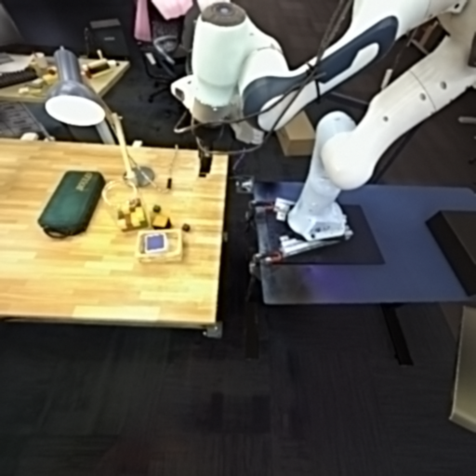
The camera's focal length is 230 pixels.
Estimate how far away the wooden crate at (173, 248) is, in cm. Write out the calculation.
Actual span ≈ 17.1 cm
Edges: (136, 247), (182, 245)
Span in pixels = √((182 − 136)² + (247 − 245)²) = 46 px
Depth = focal length × actual span / span in pixels = 230 × 17.1 / 46 = 85.5 cm
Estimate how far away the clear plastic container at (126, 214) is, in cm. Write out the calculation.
Actual span ≈ 20.7 cm
Edges: (114, 181), (136, 231)
Span in pixels = √((136 − 114)² + (231 − 181)²) = 55 px
Depth = focal length × actual span / span in pixels = 230 × 20.7 / 55 = 86.6 cm
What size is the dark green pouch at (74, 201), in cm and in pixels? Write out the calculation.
Actual span ≈ 33.5 cm
Edges: (54, 237), (93, 171)
Span in pixels = √((93 − 54)² + (237 − 171)²) = 77 px
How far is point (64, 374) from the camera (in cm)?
127.0
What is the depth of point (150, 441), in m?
1.139
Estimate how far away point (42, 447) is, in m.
1.105
